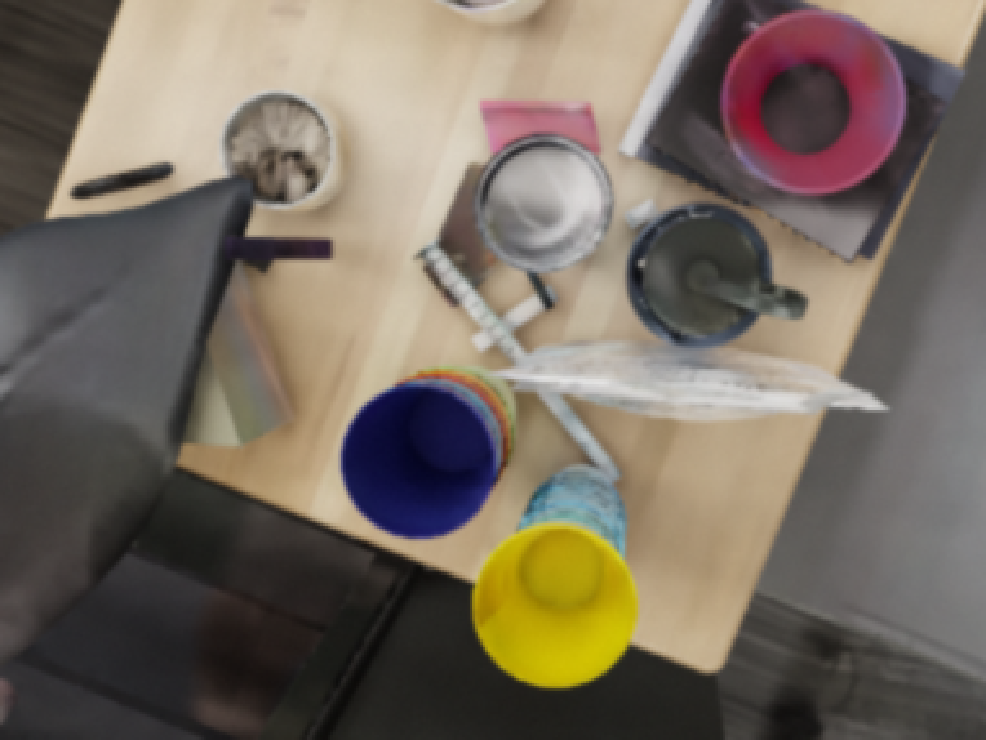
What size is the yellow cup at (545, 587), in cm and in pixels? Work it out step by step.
Actual span ≈ 8.8 cm
Opposite edges: (517, 531), (591, 678)
Span in the image = √((591 − 517)² + (678 − 531)²) = 165 px
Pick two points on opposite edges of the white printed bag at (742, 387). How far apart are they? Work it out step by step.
Actual span ≈ 23.0 cm
Opposite edges: (516, 364), (879, 401)
Span in the image = √((879 − 516)² + (401 − 364)²) = 365 px
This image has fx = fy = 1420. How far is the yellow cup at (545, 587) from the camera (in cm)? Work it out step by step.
Distance = focal length × actual span / span in the image = 1420 × 8.8 / 165 = 75.7 cm
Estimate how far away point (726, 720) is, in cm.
212.3
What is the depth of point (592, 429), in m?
1.060
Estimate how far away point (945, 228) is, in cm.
205.1
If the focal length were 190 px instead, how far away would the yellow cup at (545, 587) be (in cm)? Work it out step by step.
Distance = focal length × actual span / span in the image = 190 × 8.8 / 165 = 10.1 cm
